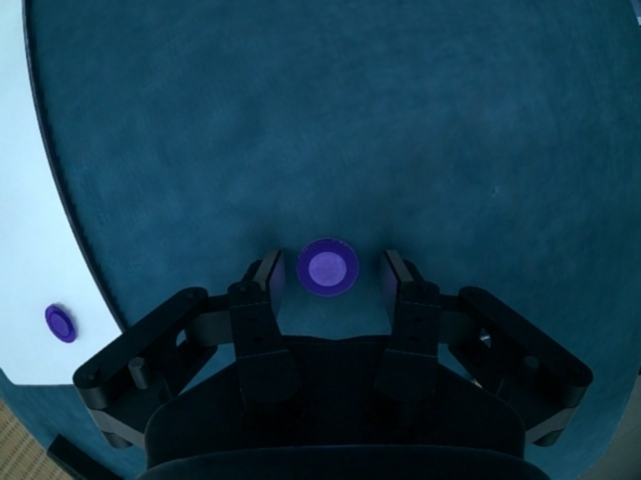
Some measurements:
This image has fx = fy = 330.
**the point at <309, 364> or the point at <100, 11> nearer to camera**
point at <309, 364>

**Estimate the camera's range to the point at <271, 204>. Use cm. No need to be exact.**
15

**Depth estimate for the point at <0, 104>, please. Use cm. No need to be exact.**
13

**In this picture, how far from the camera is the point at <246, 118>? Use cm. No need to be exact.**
14

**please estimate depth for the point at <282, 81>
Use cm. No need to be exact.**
13

